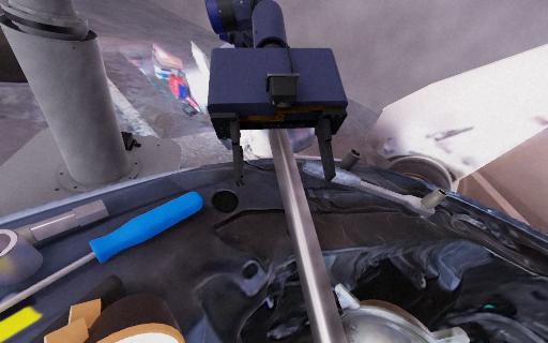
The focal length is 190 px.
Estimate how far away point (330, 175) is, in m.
0.18
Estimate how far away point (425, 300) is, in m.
0.33
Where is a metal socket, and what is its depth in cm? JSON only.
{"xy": [348, 163], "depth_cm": 38.3}
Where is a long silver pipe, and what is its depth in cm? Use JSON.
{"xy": [289, 188], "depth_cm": 25.3}
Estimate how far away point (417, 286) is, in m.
0.30
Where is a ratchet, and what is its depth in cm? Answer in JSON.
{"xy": [396, 197], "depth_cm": 34.1}
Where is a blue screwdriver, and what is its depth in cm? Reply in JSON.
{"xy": [150, 221], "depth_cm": 18.1}
